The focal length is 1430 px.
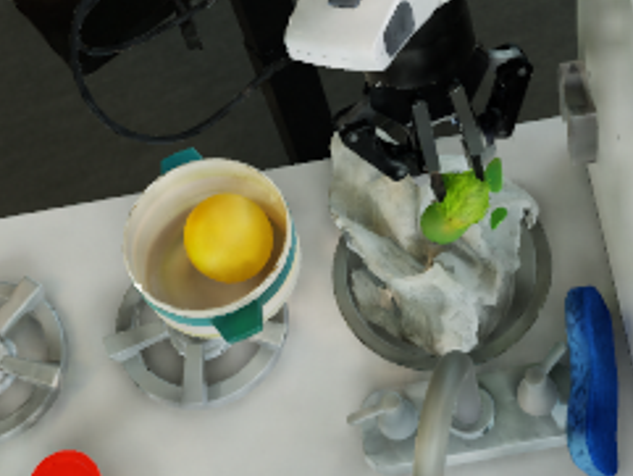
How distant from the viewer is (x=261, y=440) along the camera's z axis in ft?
3.42

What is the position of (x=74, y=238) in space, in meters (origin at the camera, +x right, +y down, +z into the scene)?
(-0.190, 0.000, 1.141)

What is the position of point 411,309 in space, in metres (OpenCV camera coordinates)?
(0.071, 0.053, 1.071)

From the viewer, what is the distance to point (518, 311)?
108.6 cm

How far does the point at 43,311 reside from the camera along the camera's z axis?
3.625 feet

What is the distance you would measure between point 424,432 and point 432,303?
20.0cm

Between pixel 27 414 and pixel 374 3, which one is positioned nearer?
pixel 374 3

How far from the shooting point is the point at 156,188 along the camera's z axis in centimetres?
105.4

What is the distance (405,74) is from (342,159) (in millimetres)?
248

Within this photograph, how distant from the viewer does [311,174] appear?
1.13 metres

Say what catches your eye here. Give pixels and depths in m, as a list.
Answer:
- green plush toy [455,206]: 0.971 m
- blue sponge [589,337]: 0.966 m
- orange yellow ball [224,238]: 1.020 m

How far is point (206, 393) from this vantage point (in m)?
1.05

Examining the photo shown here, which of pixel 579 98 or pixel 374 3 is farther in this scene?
pixel 579 98

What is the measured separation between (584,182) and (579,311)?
14.7cm

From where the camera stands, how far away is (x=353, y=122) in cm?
92.3

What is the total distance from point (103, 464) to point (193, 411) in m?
0.07

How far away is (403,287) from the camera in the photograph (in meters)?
1.04
